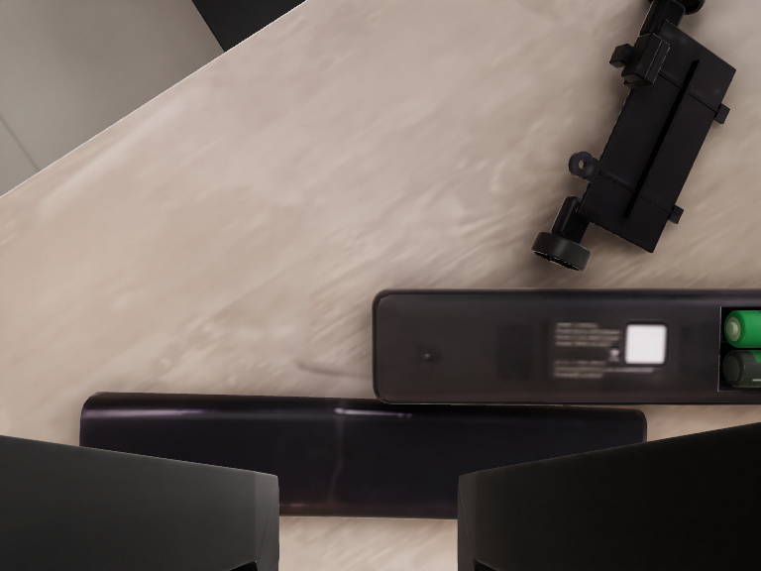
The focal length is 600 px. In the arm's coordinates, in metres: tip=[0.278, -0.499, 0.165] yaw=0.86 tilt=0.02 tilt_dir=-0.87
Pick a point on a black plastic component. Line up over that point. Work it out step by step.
Black plastic component: pixel (668, 119)
Spot straight below the gripper: (375, 385)
Error right in the image ≈ 0.084 m
Error up in the image ≈ 0.076 m
Image right, in the arm's axes = (cos(yaw), sin(yaw)) = (cos(0.86), sin(0.86)) = (0.652, 0.758)
Image up, in the arm's axes = (-sin(yaw), cos(yaw)) = (-0.758, 0.652)
Move = error right × image right + error up × image up = 0.084 × (0.652, 0.758) + 0.076 × (-0.758, 0.652) = (-0.003, 0.113) m
Target = tip + move = (0.278, -0.499) + (-0.003, 0.113) = (0.275, -0.386) m
Length of the move = √((-0.003)² + 0.113²) = 0.113 m
Lined up before moving (within 0.02 m)? 0.113 ≥ 0.02, so no
